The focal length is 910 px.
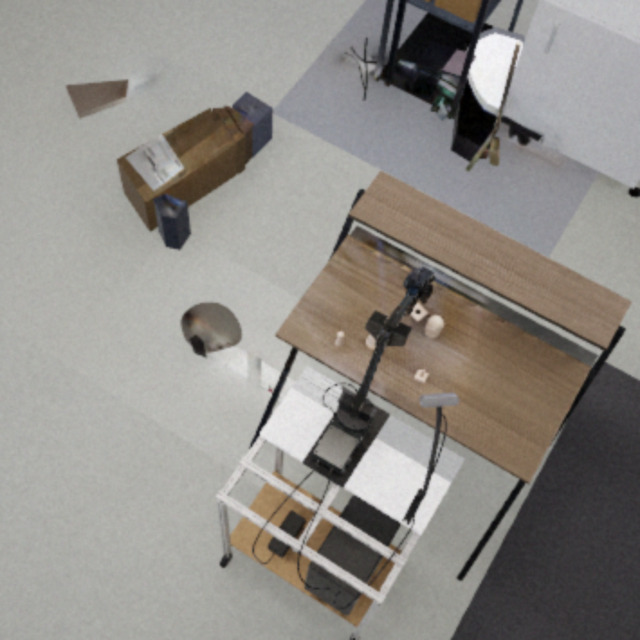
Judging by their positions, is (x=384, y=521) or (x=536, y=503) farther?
(x=536, y=503)

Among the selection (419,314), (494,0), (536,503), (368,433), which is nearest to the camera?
(368,433)

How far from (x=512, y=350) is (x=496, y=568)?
2.789 ft

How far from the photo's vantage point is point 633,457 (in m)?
3.229

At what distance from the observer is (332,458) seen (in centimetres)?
235.7

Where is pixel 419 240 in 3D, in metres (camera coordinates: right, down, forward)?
(0.280, -0.224, 2.583)

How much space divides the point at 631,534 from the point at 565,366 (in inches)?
34.27

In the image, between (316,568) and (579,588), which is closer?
(316,568)

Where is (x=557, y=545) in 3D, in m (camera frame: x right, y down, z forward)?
(0.798, 0.756, 3.063)

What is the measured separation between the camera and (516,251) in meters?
2.586

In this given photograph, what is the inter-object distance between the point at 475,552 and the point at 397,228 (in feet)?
3.613

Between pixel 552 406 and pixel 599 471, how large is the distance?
81.1 centimetres

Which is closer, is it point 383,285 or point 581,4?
point 383,285

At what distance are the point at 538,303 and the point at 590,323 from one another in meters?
0.148

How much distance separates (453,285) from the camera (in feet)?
8.797

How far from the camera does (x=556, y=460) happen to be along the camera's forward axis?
3.204 meters

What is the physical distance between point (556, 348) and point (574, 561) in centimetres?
86.4

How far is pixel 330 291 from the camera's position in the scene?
264.4 centimetres

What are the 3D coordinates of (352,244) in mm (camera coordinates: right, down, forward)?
(97, -226, 2724)

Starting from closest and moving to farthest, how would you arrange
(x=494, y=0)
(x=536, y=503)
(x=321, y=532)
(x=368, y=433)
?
1. (x=368, y=433)
2. (x=321, y=532)
3. (x=536, y=503)
4. (x=494, y=0)

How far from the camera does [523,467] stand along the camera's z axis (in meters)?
2.428

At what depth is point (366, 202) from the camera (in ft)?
8.639

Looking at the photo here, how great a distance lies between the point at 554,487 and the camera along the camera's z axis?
3.157m
